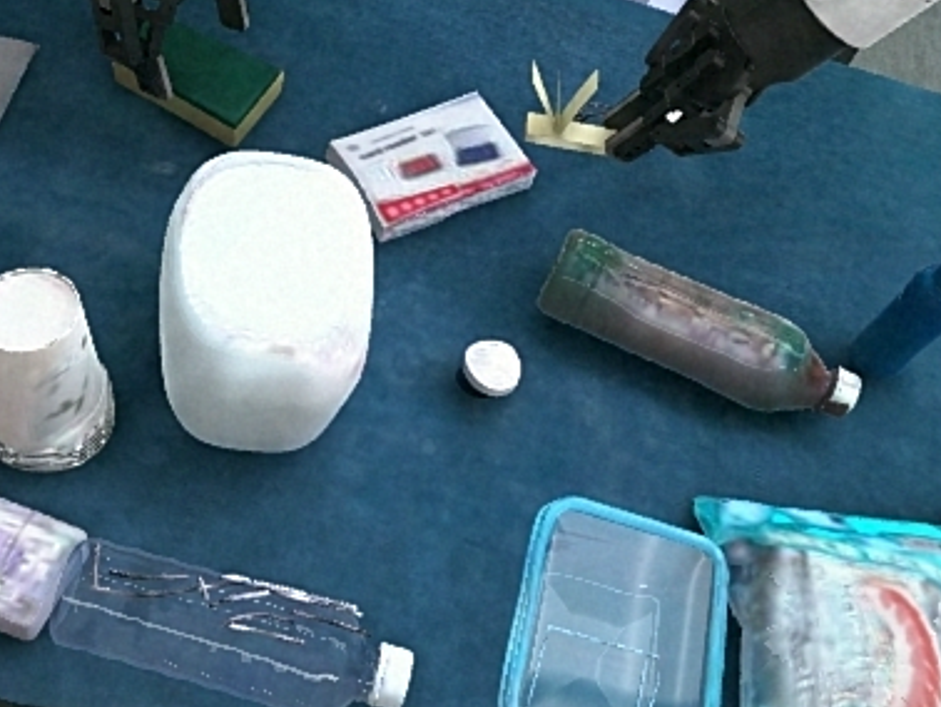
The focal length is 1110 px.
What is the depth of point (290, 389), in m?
0.587
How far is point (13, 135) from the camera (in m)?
0.780
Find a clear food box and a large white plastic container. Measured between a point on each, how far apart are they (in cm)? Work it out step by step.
Clear food box: at (641, 703), depth: about 57.6 cm
Large white plastic container: at (225, 357), depth: about 57.6 cm
Offset across the image: about 28.1 cm
Depth offset = 57.6 - 57.6 = 0.0 cm
Total distance = sqrt(offset across the image^2 + depth offset^2) = sqrt(28.1^2 + 0.0^2) = 28.1 cm
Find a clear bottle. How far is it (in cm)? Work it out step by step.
Position in the image: (155, 601)
Opposite edges: (57, 590), (375, 674)
Size in pixels = sqrt((375 - 57)^2 + (674 - 590)^2) = 329 px
True size: about 16.7 cm
Distance from the camera = focal length * true size / size in pixels = 1110 * 16.7 / 329 = 56.3 cm
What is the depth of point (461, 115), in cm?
84.7
